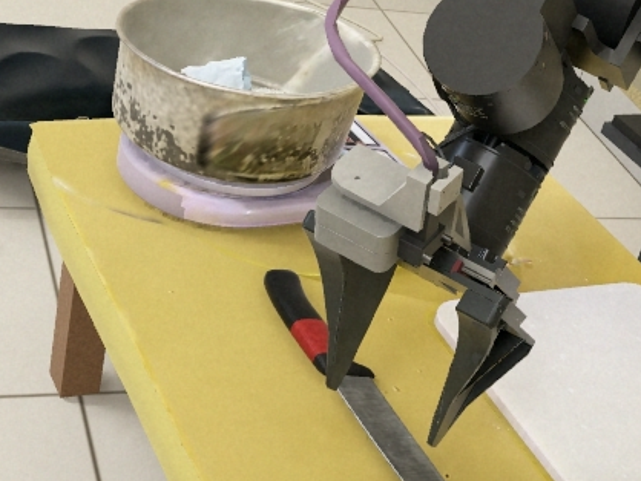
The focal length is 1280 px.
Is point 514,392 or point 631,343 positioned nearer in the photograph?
point 514,392

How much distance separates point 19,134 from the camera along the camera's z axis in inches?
51.16

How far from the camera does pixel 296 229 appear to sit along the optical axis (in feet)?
3.198

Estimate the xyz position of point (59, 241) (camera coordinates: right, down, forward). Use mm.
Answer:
(-191, 1, 946)

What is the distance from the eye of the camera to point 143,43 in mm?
1026

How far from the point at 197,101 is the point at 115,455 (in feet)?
1.096

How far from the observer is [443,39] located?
593mm

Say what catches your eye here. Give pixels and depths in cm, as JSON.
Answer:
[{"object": "knife", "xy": [384, 434], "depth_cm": 78.3}]

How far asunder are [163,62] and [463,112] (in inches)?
19.00

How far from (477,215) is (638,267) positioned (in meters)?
0.431

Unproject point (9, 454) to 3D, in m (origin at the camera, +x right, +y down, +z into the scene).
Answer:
(-0.251, 0.173, 1.047)

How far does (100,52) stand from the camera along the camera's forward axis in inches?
57.89

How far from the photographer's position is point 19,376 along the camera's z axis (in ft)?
3.705

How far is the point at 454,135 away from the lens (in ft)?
2.128

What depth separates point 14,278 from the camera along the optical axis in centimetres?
124.8

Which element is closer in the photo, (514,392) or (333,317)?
(333,317)

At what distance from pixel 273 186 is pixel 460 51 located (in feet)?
1.236

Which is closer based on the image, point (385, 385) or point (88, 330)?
point (385, 385)
